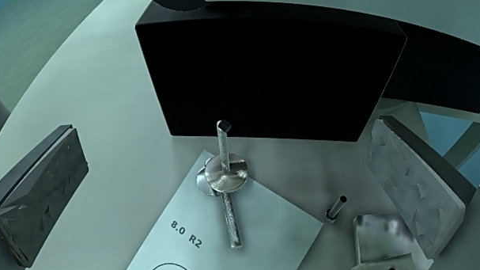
How far past the fingertips, in the pointing direction, is the shiny metal disc near (225, 169)?
=> 11.0 centimeters from the fingertips.
How far off are the gripper fingertips from the spot at (236, 156)?
=> 15.1 centimeters in a straight line.
